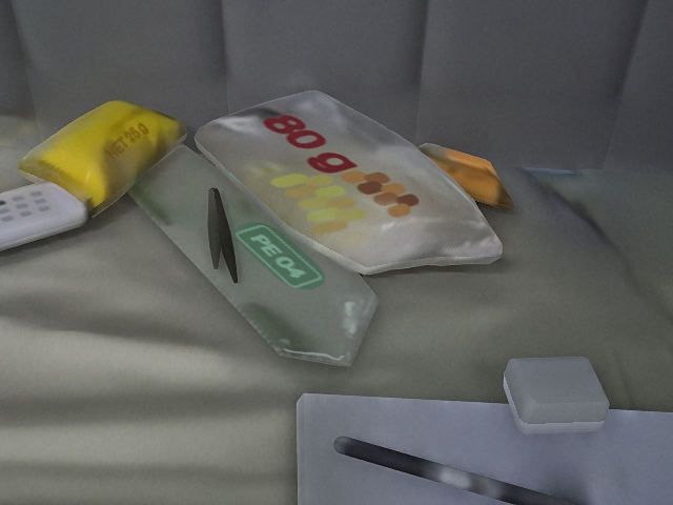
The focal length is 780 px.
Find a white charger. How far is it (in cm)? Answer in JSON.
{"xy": [556, 380], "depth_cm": 41.5}
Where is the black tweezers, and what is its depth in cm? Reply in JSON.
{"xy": [216, 204], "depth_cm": 56.2}
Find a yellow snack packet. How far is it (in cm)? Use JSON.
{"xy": [118, 139], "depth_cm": 57.8}
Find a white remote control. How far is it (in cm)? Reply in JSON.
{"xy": [22, 222], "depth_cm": 53.1}
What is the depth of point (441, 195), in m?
0.502
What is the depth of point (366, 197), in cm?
50.9
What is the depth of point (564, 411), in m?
0.404
